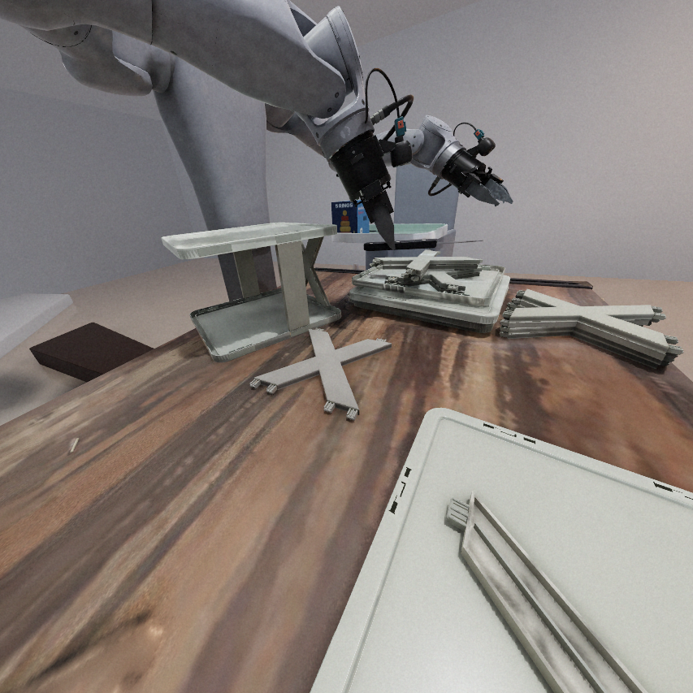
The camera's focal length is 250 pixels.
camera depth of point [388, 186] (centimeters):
37
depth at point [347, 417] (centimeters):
28
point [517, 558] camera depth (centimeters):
18
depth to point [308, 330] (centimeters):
46
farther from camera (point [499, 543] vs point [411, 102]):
point [411, 102]
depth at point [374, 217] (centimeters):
37
